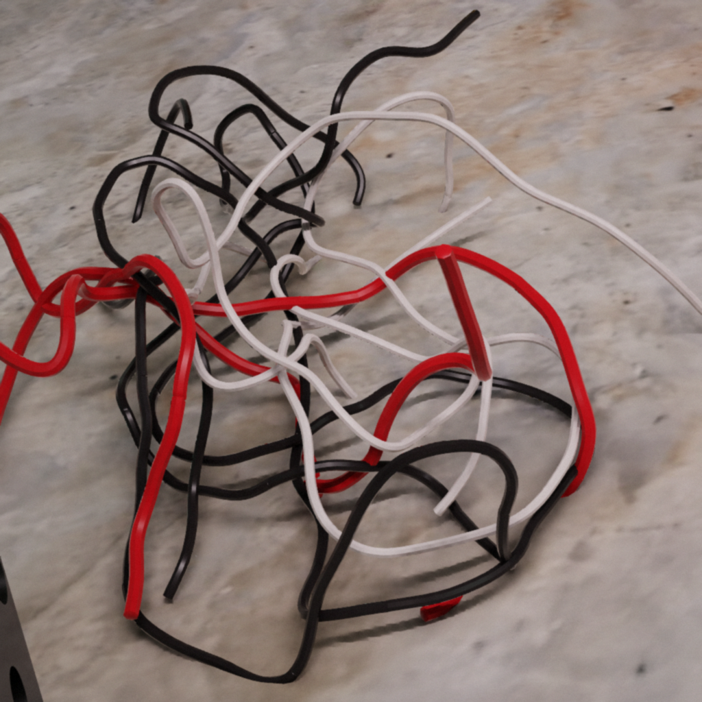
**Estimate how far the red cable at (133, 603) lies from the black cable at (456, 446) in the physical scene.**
75 millimeters

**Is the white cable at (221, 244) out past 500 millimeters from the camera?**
no

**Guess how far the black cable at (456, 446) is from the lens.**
303 millimeters

